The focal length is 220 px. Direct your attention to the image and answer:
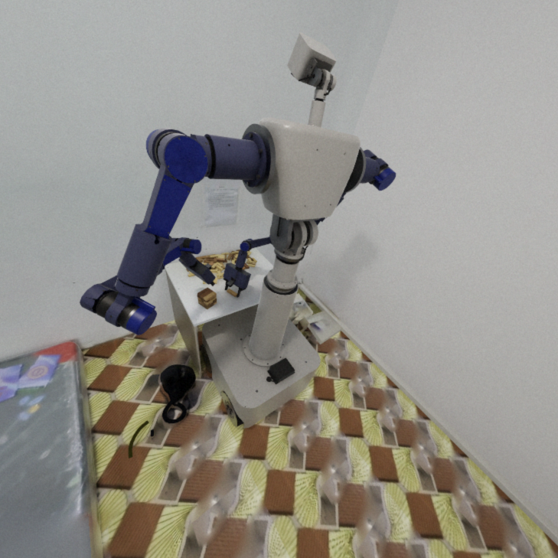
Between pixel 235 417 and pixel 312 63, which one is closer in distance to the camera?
pixel 312 63

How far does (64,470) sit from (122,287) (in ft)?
3.28

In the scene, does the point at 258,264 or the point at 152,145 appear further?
the point at 258,264

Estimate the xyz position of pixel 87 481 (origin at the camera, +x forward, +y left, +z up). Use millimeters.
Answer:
(880, 771, -821)

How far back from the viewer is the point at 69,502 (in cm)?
81.7

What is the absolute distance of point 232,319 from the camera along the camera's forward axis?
1396 millimetres

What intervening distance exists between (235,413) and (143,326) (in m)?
0.83

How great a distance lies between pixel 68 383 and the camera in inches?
43.96

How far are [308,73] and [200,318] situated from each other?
3.342ft

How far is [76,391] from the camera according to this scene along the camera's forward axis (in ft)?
3.61

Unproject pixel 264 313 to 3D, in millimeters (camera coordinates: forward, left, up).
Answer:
(1011, 67, -163)

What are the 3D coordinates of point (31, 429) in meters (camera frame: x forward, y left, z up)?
(0.956, 1.074, -0.659)

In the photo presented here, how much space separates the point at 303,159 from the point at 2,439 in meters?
1.60

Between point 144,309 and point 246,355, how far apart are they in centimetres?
78.9

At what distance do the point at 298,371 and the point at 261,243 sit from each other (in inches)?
28.72

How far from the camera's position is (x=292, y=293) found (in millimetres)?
957

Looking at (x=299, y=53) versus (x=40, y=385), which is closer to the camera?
(x=299, y=53)

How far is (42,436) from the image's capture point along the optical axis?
37.22 inches

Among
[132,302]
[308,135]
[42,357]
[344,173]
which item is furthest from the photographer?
[42,357]

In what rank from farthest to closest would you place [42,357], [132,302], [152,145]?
[42,357], [132,302], [152,145]

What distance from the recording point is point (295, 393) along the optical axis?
1.31 meters

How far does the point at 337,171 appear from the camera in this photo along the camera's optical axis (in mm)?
673

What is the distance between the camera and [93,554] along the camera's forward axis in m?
0.75
